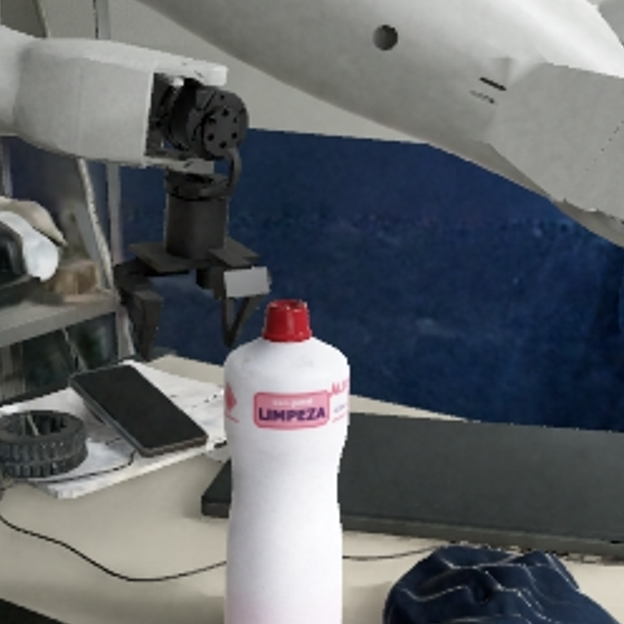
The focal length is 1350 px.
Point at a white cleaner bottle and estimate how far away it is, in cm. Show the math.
Location: (267, 532)
Edges: (231, 501), (336, 501)
Span in the image = 336 - 231 = 105 px
Actual span: about 7.1 cm
Depth = focal length * actual span / span in the image = 1350 * 7.1 / 105 = 91.3 cm
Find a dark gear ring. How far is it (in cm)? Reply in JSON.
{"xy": [6, 456], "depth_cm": 125.9}
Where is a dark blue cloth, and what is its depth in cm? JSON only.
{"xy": [456, 617], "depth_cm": 92.2}
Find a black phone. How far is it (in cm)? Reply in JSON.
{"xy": [149, 426], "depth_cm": 133.7}
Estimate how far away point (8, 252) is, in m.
2.431
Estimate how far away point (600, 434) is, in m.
1.307
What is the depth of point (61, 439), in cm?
125.9
